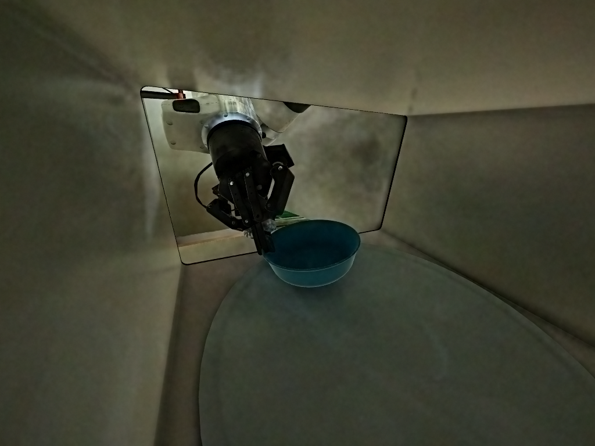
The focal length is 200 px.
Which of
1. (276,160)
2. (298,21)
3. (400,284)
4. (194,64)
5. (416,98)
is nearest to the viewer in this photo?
(298,21)

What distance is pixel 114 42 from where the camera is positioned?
92 mm

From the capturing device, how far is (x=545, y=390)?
0.483ft

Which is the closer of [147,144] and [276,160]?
[147,144]

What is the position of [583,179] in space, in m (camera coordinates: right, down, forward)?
(0.264, -0.041, 0.181)

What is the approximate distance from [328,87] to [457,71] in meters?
0.09

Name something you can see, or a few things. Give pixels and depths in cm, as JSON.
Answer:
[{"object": "blue bowl", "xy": [296, 246], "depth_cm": 28.6}]

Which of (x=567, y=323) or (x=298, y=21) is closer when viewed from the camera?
(x=298, y=21)

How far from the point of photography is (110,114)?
11.8cm

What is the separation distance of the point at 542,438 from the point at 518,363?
0.06 meters

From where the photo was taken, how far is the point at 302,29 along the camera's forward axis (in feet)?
0.24

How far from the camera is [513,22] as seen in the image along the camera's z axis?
2.46 inches

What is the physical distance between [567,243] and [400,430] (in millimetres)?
241

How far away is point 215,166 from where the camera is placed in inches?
10.18

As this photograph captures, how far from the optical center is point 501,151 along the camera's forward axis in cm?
22.8

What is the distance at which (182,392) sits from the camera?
141 millimetres

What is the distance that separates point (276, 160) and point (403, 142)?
22.2cm

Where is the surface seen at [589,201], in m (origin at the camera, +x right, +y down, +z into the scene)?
(0.268, -0.019, 0.179)
